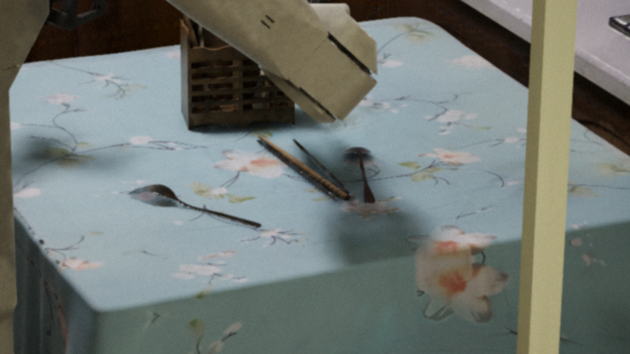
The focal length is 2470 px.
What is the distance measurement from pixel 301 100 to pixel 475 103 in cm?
88.0

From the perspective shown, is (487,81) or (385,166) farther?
(487,81)

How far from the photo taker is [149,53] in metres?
3.580

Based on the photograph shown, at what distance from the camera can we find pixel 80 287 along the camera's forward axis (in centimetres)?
283.3

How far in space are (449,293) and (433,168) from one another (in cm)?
27.1

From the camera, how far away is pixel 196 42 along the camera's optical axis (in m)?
3.304

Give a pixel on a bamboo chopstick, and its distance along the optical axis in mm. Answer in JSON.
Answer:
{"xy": [332, 188], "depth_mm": 3106}

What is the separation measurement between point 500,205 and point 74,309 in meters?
0.570

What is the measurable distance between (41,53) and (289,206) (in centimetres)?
136.1

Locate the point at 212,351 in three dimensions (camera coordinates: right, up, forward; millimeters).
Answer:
(-118, -202, 2850)

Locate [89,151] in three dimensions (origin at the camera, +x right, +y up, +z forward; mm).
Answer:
(-295, 34, 3228)

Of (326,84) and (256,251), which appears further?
(256,251)

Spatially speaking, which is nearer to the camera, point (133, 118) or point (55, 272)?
point (55, 272)

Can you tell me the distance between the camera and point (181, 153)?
3.222m

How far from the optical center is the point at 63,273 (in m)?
2.872

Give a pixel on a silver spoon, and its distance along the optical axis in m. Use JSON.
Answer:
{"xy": [368, 198], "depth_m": 3.083}

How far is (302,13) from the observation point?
2.513 m

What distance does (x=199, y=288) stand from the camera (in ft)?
9.294

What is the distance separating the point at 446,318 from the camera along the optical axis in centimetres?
297.0
